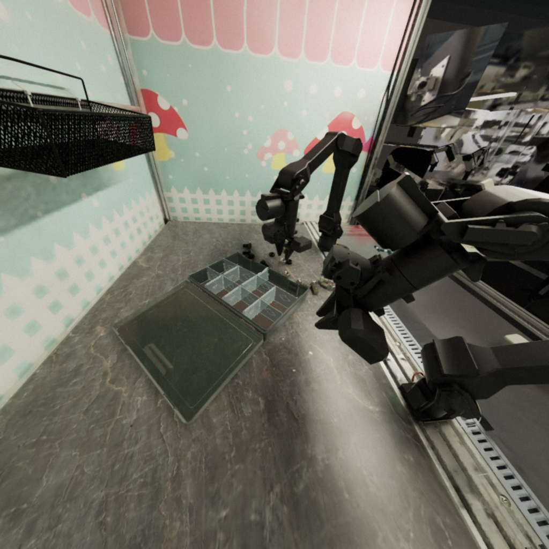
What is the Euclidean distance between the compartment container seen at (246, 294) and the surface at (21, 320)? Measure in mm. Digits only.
456
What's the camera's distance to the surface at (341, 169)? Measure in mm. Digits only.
643
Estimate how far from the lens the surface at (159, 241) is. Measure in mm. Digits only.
805
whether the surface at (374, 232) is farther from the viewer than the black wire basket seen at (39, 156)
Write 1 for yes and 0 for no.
0
